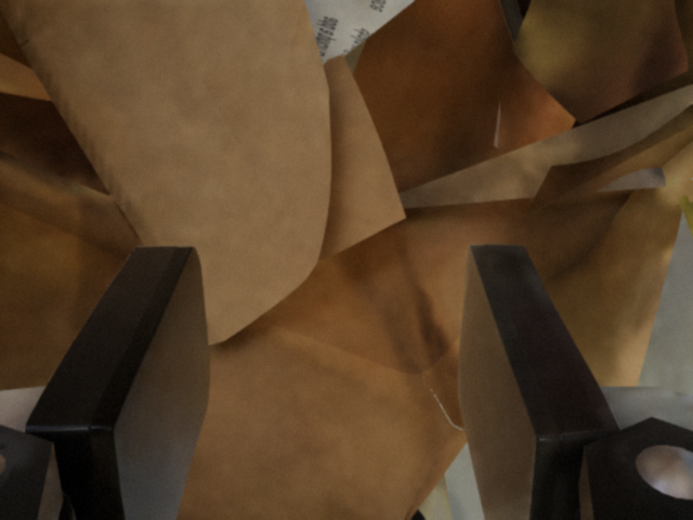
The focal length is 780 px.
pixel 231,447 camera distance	25.0 centimetres
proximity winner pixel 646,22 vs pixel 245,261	pixel 646,22
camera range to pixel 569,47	16.3 centimetres
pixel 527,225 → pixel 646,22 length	9.2 centimetres
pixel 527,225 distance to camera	24.4 centimetres
